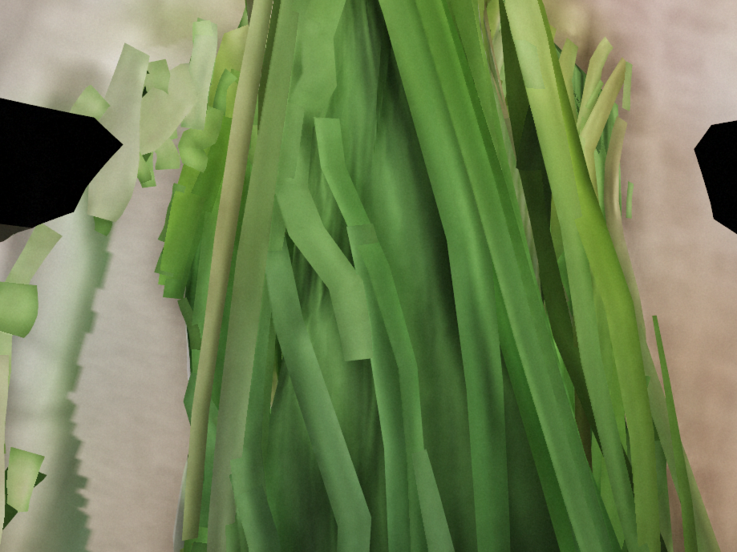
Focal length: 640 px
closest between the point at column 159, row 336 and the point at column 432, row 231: point at column 432, row 231
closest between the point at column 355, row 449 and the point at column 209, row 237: point at column 355, row 449
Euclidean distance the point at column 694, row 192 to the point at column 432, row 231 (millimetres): 140
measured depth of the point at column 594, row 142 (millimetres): 190
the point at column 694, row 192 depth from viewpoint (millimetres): 195
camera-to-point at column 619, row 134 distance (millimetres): 190
